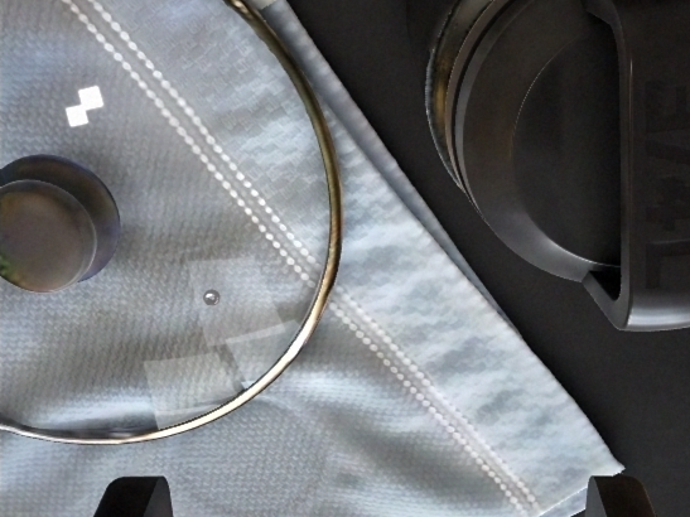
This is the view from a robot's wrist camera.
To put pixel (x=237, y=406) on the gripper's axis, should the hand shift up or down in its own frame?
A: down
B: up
A
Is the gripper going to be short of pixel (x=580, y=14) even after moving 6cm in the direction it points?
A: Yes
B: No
A
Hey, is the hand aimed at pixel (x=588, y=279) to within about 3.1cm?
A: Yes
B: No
B
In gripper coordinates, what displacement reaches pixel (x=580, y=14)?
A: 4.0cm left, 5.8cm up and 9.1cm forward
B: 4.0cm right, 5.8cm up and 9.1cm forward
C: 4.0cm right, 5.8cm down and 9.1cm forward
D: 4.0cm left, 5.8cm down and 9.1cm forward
B
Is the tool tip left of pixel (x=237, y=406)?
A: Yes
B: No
B
